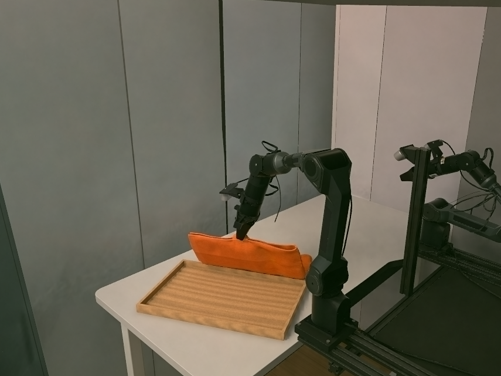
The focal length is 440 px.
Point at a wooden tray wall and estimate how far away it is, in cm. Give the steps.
Pixel: (263, 331)
Endpoints: (138, 307), (280, 335)
Apparent size = √((280 − 138)² + (335 − 307)²) = 145 px
Real size ≈ 41.0 cm
Depth = focal length × real size / apparent size = 440 × 41.0 / 145 = 124.4 cm
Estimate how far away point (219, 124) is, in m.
1.73
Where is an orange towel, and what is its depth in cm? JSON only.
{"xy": [246, 255], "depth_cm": 130.6}
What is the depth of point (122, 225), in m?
1.48
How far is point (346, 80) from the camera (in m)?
1.98
